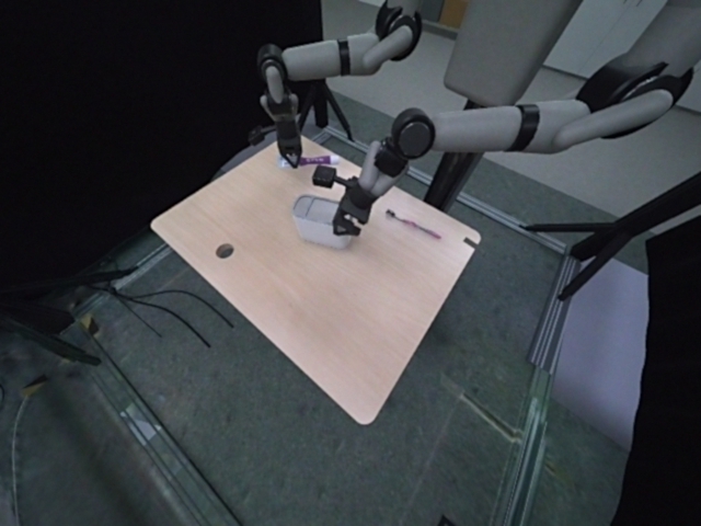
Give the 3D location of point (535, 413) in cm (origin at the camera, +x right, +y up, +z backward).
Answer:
(78.2, -63.8, -92.9)

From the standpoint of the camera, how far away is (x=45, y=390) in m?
0.941

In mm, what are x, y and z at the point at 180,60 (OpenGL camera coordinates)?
(-934, 1108, -1202)

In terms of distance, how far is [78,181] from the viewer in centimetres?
113.1

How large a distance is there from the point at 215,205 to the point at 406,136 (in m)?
0.620

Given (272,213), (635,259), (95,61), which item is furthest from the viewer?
(635,259)

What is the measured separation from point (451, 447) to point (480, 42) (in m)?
1.275

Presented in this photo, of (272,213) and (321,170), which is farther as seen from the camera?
(272,213)

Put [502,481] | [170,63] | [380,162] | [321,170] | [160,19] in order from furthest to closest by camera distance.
[170,63] → [160,19] → [502,481] → [321,170] → [380,162]

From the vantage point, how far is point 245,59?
1445mm

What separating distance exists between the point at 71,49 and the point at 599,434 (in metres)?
2.753

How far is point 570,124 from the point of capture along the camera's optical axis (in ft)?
0.998

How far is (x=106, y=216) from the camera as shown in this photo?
1.225 metres

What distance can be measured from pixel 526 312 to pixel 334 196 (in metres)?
1.182

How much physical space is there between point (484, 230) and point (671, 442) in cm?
110.6

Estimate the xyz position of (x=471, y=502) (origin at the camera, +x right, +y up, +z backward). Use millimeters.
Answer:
(450, -890, -815)

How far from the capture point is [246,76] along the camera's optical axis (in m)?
1.502

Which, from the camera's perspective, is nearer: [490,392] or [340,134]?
[490,392]

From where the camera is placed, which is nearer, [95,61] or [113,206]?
[95,61]

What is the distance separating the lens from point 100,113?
3.538 ft

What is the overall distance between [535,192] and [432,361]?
1.466 m

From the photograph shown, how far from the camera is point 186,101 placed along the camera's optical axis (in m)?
1.318

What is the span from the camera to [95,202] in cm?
118.9
